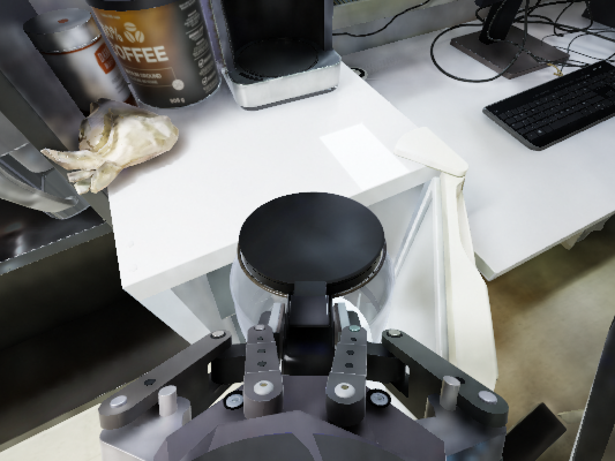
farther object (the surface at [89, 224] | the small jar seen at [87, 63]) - the surface at [89, 224]
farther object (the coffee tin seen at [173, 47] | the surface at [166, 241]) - the coffee tin seen at [173, 47]
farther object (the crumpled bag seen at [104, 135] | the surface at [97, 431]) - the surface at [97, 431]
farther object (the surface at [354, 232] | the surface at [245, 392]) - the surface at [354, 232]
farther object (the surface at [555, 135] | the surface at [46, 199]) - the surface at [555, 135]
